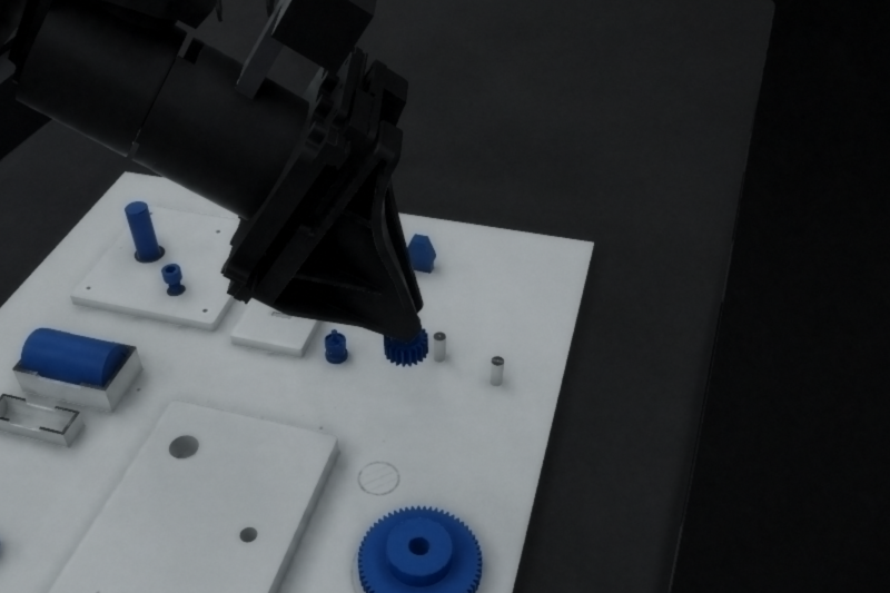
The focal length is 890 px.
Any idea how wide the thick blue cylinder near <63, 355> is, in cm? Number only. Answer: 3.0
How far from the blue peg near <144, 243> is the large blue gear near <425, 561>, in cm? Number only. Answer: 31.9
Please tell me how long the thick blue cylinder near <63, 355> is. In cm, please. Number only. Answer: 6.0
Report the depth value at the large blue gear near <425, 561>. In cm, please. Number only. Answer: 43.6
